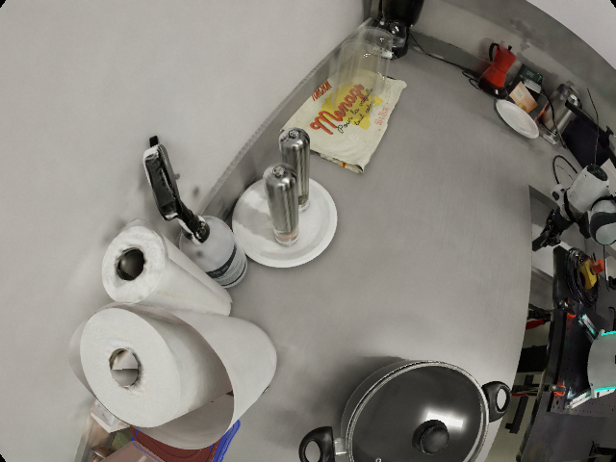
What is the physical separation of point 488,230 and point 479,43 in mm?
932

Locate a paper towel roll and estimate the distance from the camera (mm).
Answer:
(166, 404), 178 mm

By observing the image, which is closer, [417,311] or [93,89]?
[93,89]

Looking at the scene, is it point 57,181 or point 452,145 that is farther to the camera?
point 452,145

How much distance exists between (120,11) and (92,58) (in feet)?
0.195

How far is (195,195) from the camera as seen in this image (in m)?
0.455

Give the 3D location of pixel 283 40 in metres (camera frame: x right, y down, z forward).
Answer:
(-0.054, -0.419, 0.471)

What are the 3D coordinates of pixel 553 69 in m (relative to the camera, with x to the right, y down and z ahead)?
(1.129, -0.740, 0.650)

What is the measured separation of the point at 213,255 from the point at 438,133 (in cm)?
73.5

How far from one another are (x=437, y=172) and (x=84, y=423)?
3.334 ft

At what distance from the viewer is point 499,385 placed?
320mm

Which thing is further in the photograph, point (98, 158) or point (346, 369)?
point (346, 369)

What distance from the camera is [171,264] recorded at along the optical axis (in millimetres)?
258

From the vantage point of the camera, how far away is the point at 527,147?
2.399ft

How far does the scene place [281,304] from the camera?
49.6cm

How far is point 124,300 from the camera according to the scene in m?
0.221

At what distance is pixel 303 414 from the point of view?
1.324 feet

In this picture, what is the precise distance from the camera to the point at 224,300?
0.452 metres

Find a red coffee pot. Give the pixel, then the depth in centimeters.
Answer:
(490,77), 80.2 centimeters
